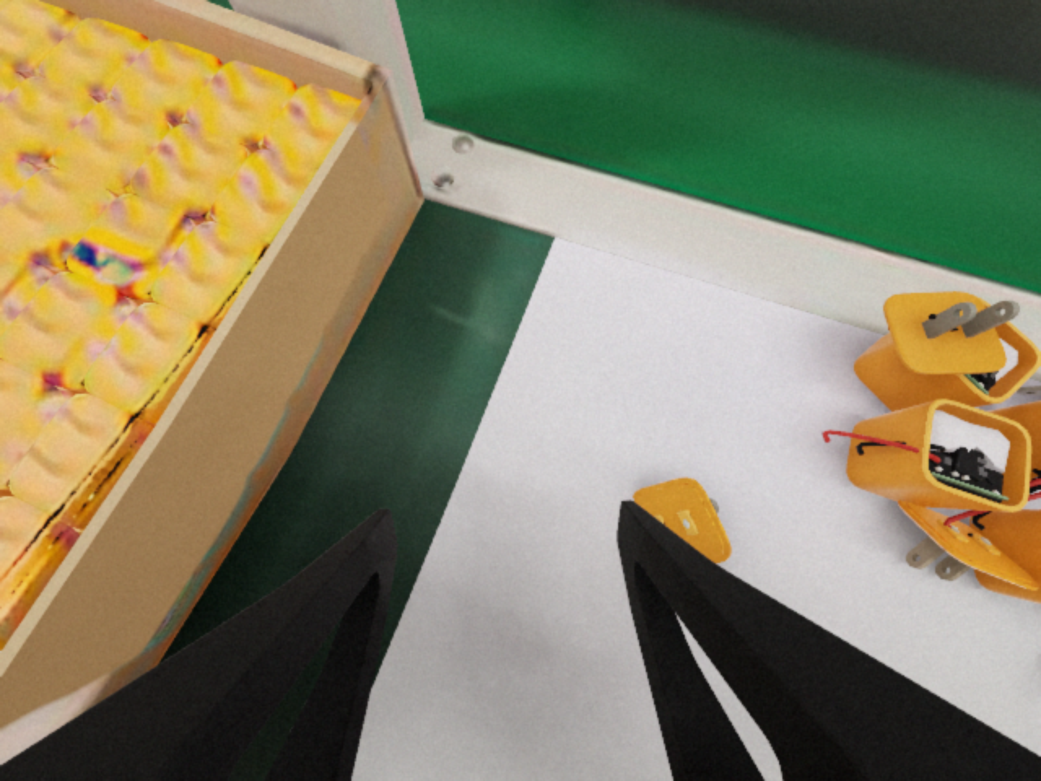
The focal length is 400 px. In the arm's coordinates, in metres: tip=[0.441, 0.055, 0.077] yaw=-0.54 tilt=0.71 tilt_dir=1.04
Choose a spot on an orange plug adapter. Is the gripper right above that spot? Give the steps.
Orange plug adapter: at (913, 451)
Where the gripper would land: (510, 512)
Offset right in the picture ≈ 0.136 m
Offset up in the picture ≈ 0.018 m
Picture right, in the arm's axes = (cos(yaw), sin(yaw)) = (cos(-0.54), sin(-0.54)) = (0.858, -0.514)
Picture up, in the arm's axes = (-sin(yaw), cos(yaw)) = (0.514, 0.858)
Move = offset right · picture right + offset up · picture up = 0.136 · (0.858, -0.514) + 0.018 · (0.514, 0.858) = (0.126, -0.054) m
Target = tip + move = (0.441, 0.055) + (0.126, -0.054) = (0.567, 0.001) m
Distance to move = √(0.126² + (-0.054)²) = 0.137 m
Lined up (within 0.02 m)? 0.137 ≥ 0.02, so no
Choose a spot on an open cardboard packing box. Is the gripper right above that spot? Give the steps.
Open cardboard packing box: at (199, 475)
Where the gripper would land: (510, 512)
Offset right in the picture ≈ -0.094 m
Offset up in the picture ≈ 0.016 m
Picture right, in the arm's axes = (cos(yaw), sin(yaw)) = (cos(-0.54), sin(-0.54)) = (0.858, -0.514)
Picture up, in the arm's axes = (-sin(yaw), cos(yaw)) = (0.514, 0.858)
Move = offset right · picture right + offset up · picture up = -0.094 · (0.858, -0.514) + 0.016 · (0.514, 0.858) = (-0.072, 0.062) m
Target = tip + move = (0.441, 0.055) + (-0.072, 0.062) = (0.369, 0.117) m
Distance to move = √((-0.072)² + 0.062²) = 0.095 m
Lined up (within 0.02 m)? 0.095 ≥ 0.02, so no
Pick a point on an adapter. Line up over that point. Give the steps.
Adapter: at (931, 329)
Where the gripper would land: (510, 512)
Offset right in the picture ≈ 0.146 m
Offset up in the picture ≈ 0.057 m
Picture right, in the arm's axes = (cos(yaw), sin(yaw)) = (cos(-0.54), sin(-0.54)) = (0.858, -0.514)
Picture up, in the arm's axes = (-sin(yaw), cos(yaw)) = (0.514, 0.858)
Move = offset right · picture right + offset up · picture up = 0.146 · (0.858, -0.514) + 0.057 · (0.514, 0.858) = (0.155, -0.026) m
Target = tip + move = (0.441, 0.055) + (0.155, -0.026) = (0.596, 0.029) m
Distance to move = √(0.155² + (-0.026)²) = 0.157 m
Lined up already (within 0.02 m)? 0.157 ≥ 0.02, so no
